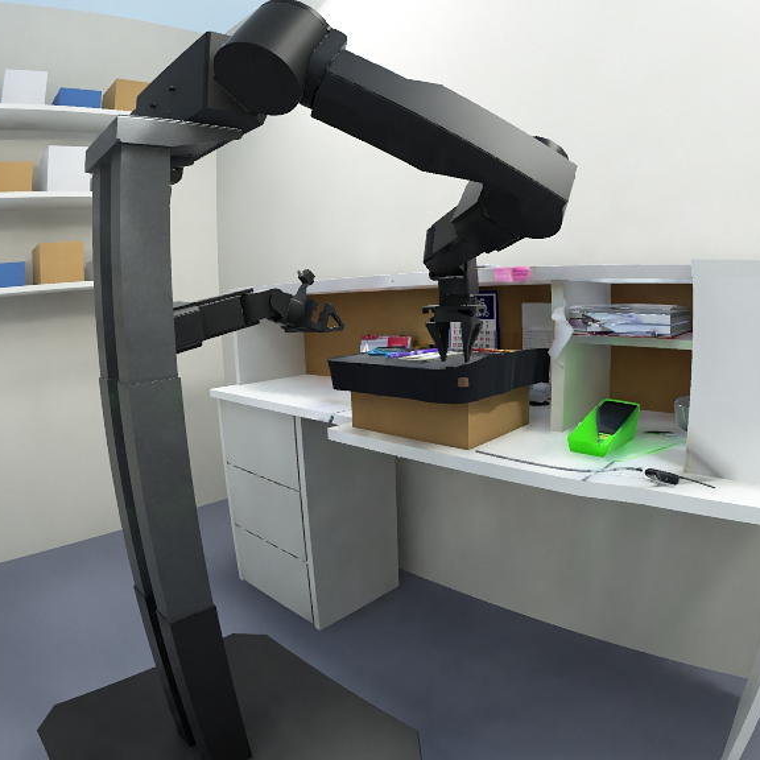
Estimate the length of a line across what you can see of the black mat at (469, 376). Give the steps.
Real size ~ 45.9 cm
Edge pixels: (331, 378), (548, 375)
Size in the image = sqrt((548 - 331)**2 + (378 - 375)**2) = 217 px
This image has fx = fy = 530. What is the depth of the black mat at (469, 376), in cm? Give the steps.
Distance from the camera = focal length * real size / size in the image = 530 * 45.9 / 217 = 112.1 cm
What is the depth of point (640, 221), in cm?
117.3
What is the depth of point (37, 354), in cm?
193.3
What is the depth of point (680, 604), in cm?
120.3
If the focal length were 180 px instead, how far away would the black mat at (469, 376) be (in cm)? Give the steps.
Distance from the camera = focal length * real size / size in the image = 180 * 45.9 / 217 = 38.1 cm
